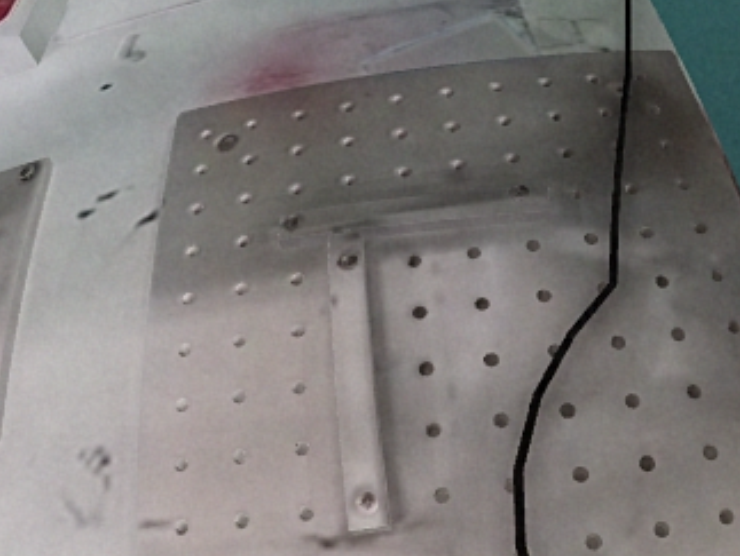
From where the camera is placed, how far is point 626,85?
12.90 inches

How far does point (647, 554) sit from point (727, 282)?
0.399ft

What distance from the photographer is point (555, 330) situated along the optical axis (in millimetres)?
265

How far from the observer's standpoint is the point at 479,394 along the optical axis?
256 mm

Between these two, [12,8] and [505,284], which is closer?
[505,284]

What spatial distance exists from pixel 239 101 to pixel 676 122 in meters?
0.226

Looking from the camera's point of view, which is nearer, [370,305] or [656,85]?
[370,305]

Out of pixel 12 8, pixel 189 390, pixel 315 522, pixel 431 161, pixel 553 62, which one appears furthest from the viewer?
pixel 12 8

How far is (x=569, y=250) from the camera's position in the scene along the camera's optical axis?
0.284m

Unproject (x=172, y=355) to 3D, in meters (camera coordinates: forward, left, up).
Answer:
(0.289, 0.084, -0.031)

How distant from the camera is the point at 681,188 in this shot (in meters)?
0.300

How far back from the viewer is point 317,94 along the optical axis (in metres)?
0.361

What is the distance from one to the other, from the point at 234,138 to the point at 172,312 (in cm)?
10.1

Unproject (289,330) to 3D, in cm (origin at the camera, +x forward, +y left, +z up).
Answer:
(28.5, 3.3, -2.1)

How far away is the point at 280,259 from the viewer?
0.306 metres

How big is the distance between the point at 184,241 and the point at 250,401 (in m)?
0.092

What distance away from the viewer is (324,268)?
29.9 centimetres
